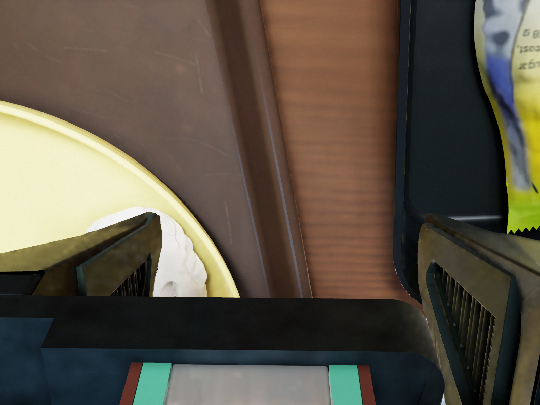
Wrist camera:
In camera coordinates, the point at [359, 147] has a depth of 239 mm.
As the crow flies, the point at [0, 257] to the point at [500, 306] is 82 mm.
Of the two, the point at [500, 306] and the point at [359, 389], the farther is the point at [500, 306].
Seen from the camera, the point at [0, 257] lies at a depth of 117 mm.
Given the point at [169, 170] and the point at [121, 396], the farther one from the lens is the point at [169, 170].
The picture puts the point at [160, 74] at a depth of 224 mm.
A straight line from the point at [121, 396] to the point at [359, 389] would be 30 mm long.
